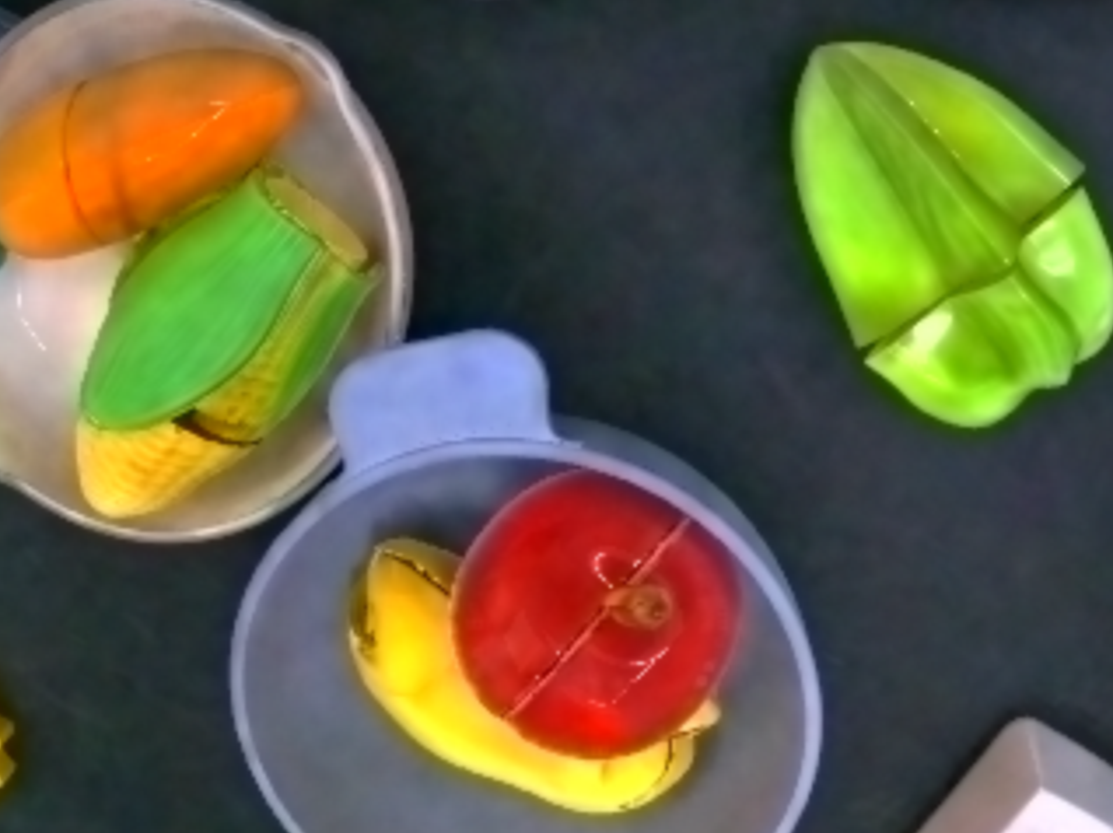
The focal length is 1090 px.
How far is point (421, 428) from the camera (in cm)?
18.5
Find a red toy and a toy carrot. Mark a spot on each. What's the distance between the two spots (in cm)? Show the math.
Red toy: pixel (589, 533), depth: about 18.7 cm
Toy carrot: pixel (36, 169), depth: about 18.4 cm
Offset in the image plane: about 13.0 cm
Depth offset = 18.7 - 18.4 = 0.3 cm
Total distance = sqrt(offset in the image plane^2 + depth offset^2) = sqrt(13.0^2 + 0.3^2) = 13.0 cm
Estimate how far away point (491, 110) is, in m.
0.210
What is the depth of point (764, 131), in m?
0.207
